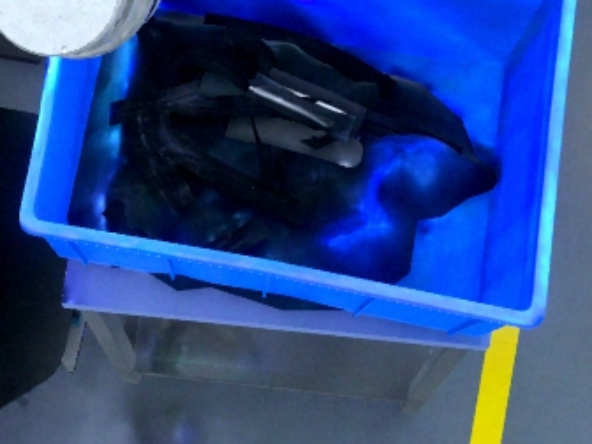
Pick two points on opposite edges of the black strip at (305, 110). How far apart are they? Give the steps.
True size ≈ 12.9 cm
Edges: (250, 85), (350, 130)
Size in the image = √((350 − 250)² + (130 − 85)²) = 110 px
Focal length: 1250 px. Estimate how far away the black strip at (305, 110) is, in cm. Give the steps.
Depth = focal length × true size / size in the image = 1250 × 12.9 / 110 = 146.6 cm
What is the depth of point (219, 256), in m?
1.36
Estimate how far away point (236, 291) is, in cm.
153.4
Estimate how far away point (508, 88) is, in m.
1.54
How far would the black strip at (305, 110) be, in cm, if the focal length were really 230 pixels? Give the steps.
Depth = focal length × true size / size in the image = 230 × 12.9 / 110 = 27.0 cm
